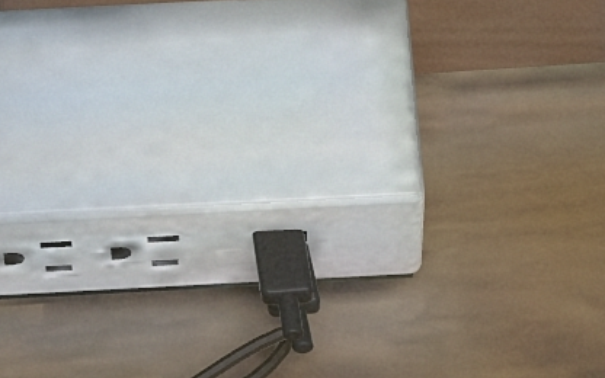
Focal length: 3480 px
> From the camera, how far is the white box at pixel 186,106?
98.0 cm
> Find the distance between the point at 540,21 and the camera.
111.8 cm
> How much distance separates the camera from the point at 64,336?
99.3 cm
